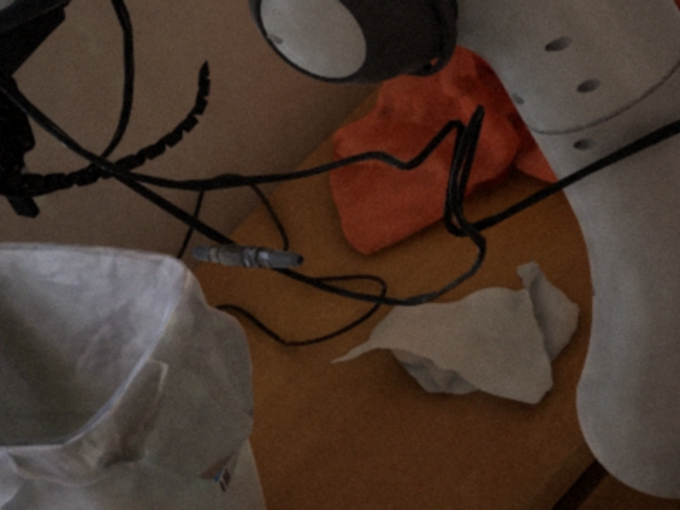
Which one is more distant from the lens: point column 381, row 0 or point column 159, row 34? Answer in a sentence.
Checking point column 381, row 0 against point column 159, row 34, the farther from the camera turns out to be point column 159, row 34.

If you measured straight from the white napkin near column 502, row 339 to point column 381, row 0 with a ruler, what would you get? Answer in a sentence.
The segment joining the white napkin near column 502, row 339 and point column 381, row 0 has a length of 2.6 ft.

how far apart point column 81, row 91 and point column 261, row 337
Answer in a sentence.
Taking depth into account, point column 81, row 91 and point column 261, row 337 are 0.8 ft apart.

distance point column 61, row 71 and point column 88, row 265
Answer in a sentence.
Point column 61, row 71 and point column 88, row 265 are 1.2 ft apart.

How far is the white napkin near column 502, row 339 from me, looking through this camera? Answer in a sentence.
As far as I can tell, the white napkin near column 502, row 339 is 8.2 ft from the camera.

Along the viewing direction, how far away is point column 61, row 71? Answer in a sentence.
The photo places point column 61, row 71 at a depth of 8.7 ft.

